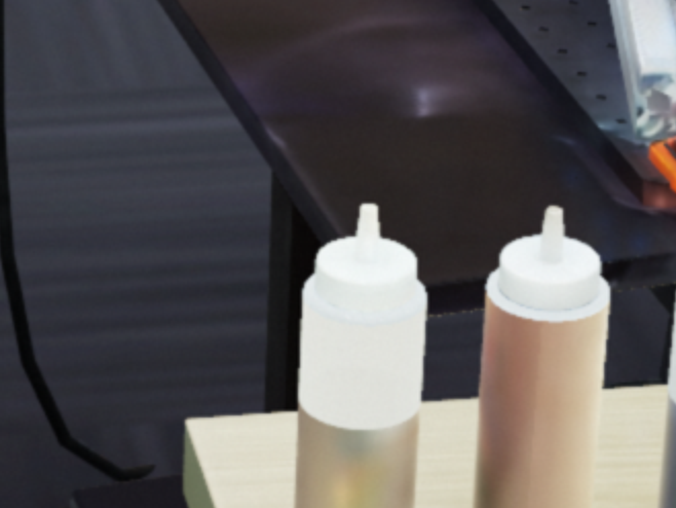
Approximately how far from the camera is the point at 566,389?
4.977 ft

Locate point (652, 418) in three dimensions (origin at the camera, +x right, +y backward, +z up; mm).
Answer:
(137, -1714, -72)

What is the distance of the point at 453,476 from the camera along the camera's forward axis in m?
1.664

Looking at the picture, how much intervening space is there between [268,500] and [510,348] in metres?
0.173

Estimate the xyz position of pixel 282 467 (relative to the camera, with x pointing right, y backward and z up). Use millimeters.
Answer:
(-24, -1664, -91)

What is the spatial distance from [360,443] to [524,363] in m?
0.071

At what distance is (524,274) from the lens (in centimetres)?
150.3

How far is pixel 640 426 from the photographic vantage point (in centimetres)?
170.7

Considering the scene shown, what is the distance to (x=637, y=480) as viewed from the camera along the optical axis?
166.8 cm

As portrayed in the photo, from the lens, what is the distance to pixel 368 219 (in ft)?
4.909

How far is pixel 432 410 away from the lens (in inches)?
67.40

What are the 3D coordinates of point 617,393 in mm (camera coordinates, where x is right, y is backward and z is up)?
(123, -1732, -62)

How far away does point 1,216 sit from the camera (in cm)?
282.3

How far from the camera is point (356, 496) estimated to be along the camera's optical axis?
1.531m

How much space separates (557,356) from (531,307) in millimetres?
22

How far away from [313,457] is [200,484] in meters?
0.146
